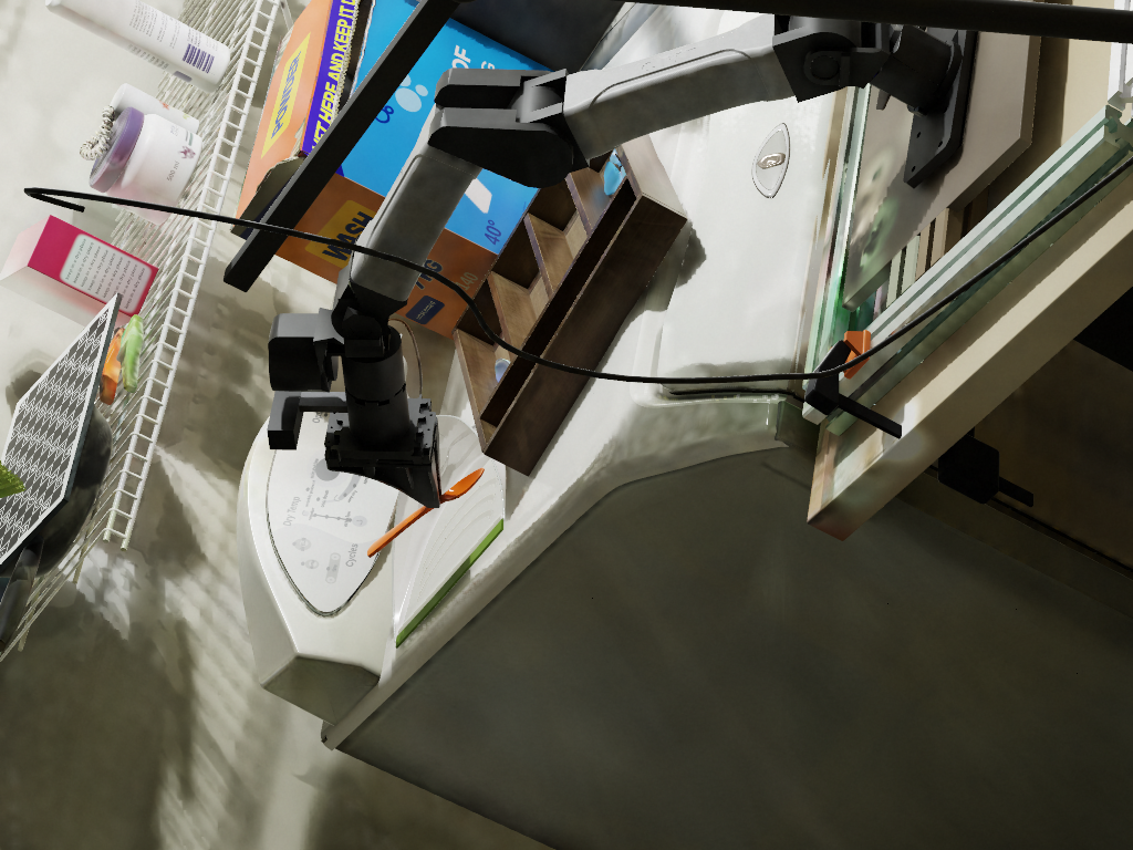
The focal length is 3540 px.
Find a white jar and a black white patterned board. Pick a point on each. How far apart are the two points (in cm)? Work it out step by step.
White jar: pixel (158, 164), depth ≈ 374.0 cm
Black white patterned board: pixel (42, 447), depth ≈ 350.2 cm
Offset in the image plane ≈ 31.1 cm
Depth offset = 374.0 - 350.2 = 23.8 cm
Straight-line distance = √(offset in the image plane² + depth offset²) = √(31.1² + 23.8²) = 39.2 cm
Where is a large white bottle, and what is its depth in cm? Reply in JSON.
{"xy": [139, 30], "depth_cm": 381.4}
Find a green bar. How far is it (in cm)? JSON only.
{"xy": [130, 341], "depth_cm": 358.0}
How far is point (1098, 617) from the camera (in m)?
3.165
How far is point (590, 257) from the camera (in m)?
3.301
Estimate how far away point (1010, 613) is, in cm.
318.1
